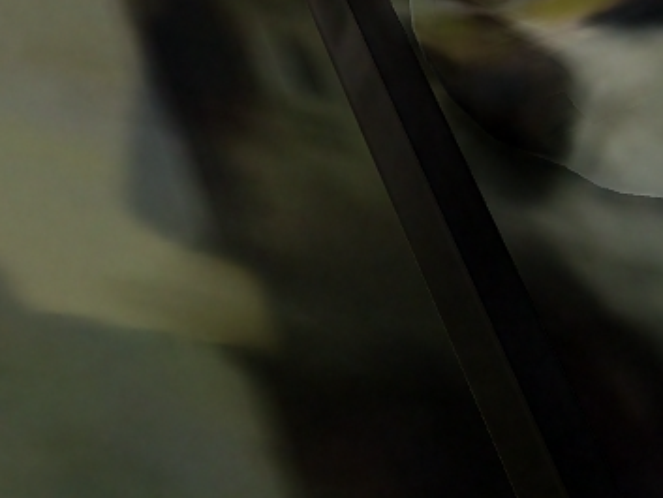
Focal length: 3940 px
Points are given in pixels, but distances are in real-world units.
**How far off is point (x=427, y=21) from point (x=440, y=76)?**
0.2 ft

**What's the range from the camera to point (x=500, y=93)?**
5.0 ft

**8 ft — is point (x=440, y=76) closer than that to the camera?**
yes

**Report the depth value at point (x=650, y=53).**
4.9 ft

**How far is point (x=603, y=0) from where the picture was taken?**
5.1 ft

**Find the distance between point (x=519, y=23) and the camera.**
5.2 ft

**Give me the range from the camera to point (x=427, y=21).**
5.2 ft

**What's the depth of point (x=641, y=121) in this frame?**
4.9 ft

